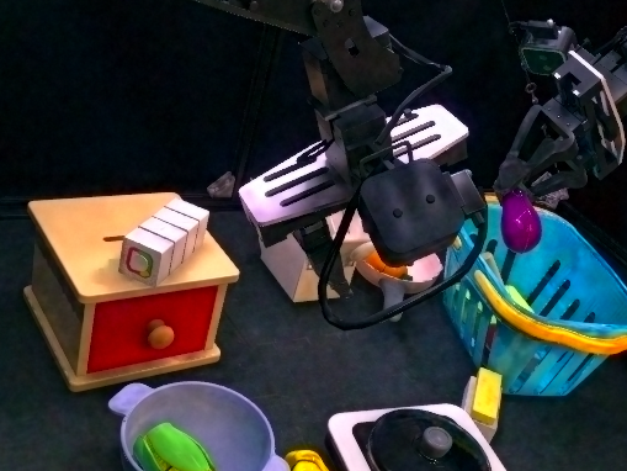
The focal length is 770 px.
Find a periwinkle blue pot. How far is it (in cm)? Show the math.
Pixel: (240, 435)
Edges: (123, 466), (267, 419)
Size in the image = √((267 - 123)² + (466 - 419)²) = 151 px
Actual size ≈ 12.3 cm
Depth = focal length × actual size / size in the image = 770 × 12.3 / 151 = 62.7 cm
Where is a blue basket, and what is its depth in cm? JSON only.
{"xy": [510, 334], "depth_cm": 79.7}
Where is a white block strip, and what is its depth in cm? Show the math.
Pixel: (154, 266)
Edges: (122, 247), (169, 267)
Size in the image = √((169 - 122)² + (267 - 247)²) = 51 px
Actual size ≈ 4.3 cm
Depth = focal length × actual size / size in the image = 770 × 4.3 / 51 = 64.9 cm
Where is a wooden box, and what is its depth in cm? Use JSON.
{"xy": [104, 328], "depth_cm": 67.2}
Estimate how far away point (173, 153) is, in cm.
95.7
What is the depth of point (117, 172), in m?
0.934
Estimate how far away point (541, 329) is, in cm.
75.2
